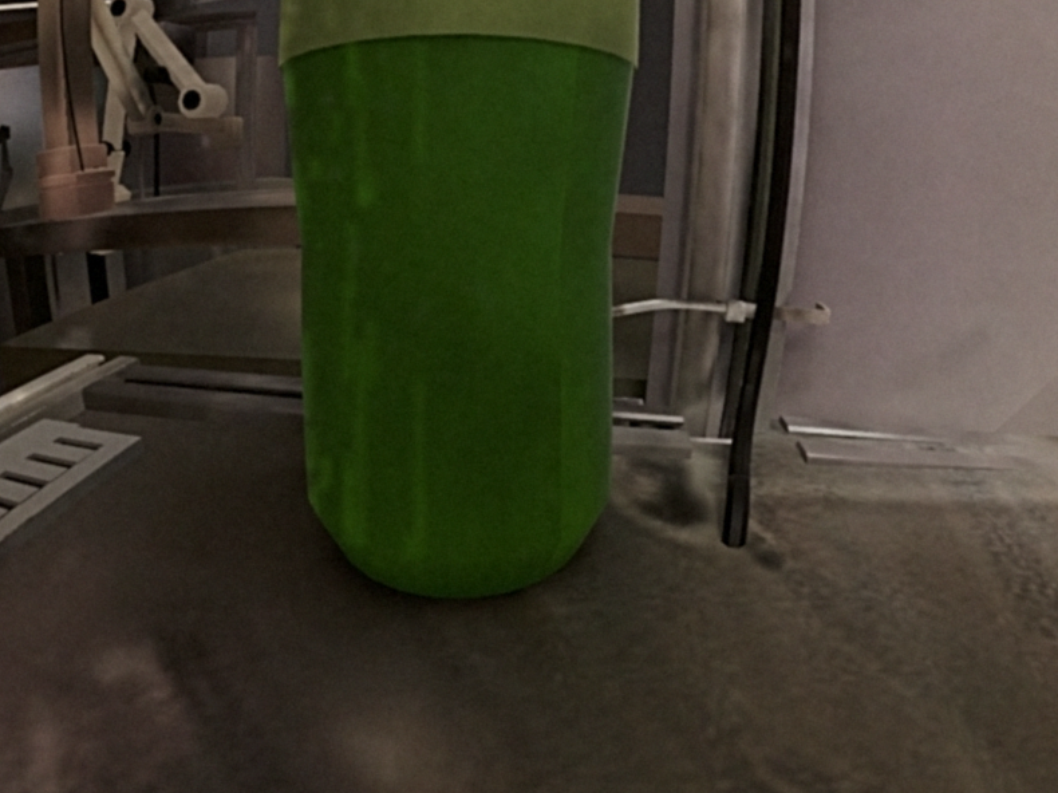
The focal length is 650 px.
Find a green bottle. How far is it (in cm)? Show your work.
Location: (445, 476)
Edges: (300, 239), (611, 239)
Apparent size = 611 − 300 = 311 px
Real size ≈ 4.9 cm
Depth = focal length × real size ÷ apparent size = 650 × 4.9 ÷ 311 = 10.2 cm
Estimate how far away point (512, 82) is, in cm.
7.7
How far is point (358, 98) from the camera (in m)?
0.08
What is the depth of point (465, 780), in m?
0.07
